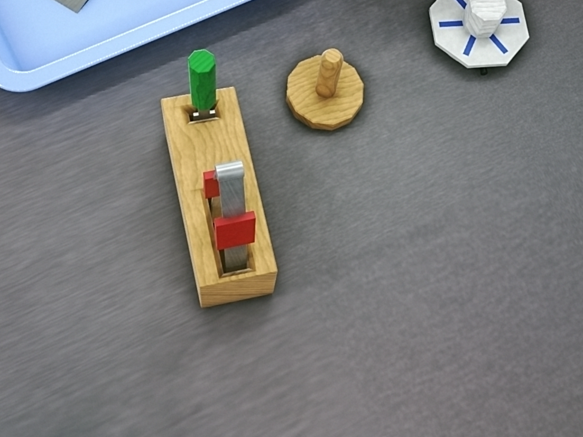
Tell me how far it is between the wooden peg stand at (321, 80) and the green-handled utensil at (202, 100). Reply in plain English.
Straight-line distance, the wooden peg stand at (321, 80) to the green-handled utensil at (202, 100): 0.114 meters.
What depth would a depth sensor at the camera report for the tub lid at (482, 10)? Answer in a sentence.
The z-distance from the camera to the tub lid at (482, 10) is 0.675 meters.
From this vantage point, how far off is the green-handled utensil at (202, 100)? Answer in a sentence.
From the look of it, the green-handled utensil at (202, 100) is 0.577 meters from the camera.
